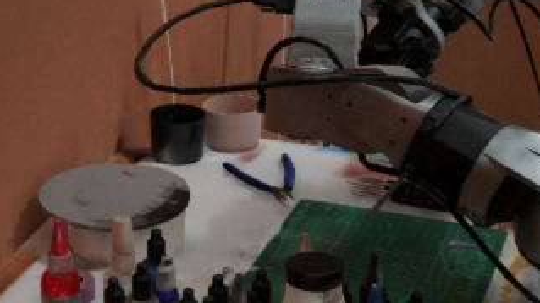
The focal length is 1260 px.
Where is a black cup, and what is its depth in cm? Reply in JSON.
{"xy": [187, 124], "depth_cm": 145.9}
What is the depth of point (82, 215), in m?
1.24
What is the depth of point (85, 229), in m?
1.23
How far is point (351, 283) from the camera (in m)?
1.20
